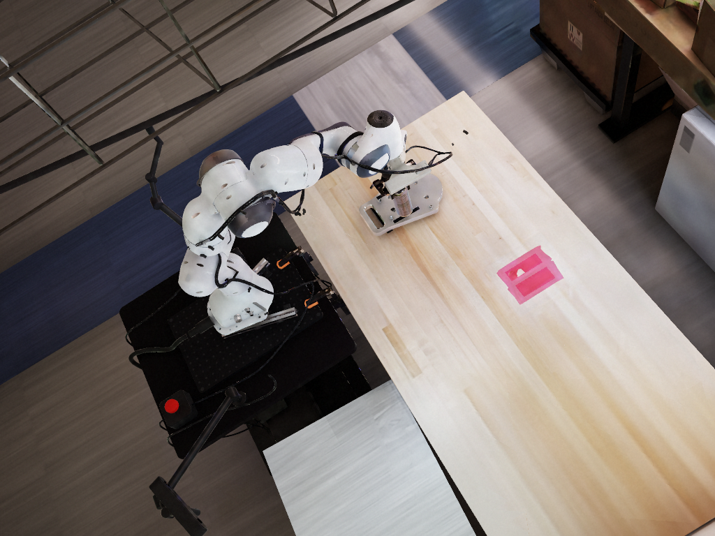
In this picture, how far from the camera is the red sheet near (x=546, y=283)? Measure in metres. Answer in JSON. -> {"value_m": 2.04}
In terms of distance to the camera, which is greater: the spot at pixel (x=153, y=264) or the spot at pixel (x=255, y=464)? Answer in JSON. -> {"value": "spot at pixel (x=153, y=264)"}
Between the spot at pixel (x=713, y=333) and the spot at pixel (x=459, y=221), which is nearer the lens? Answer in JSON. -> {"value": "spot at pixel (x=459, y=221)"}
